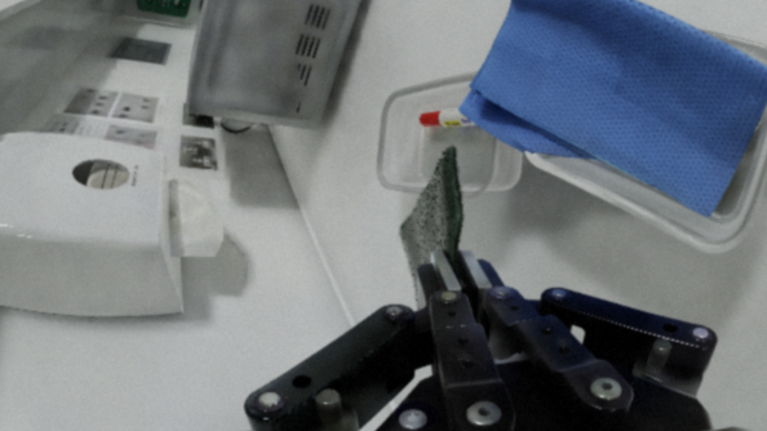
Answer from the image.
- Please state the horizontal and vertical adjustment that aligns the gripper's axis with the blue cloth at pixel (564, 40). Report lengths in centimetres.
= 10.0 right and 11.5 up
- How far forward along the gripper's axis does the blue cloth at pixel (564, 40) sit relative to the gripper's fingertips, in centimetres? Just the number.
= 9.8
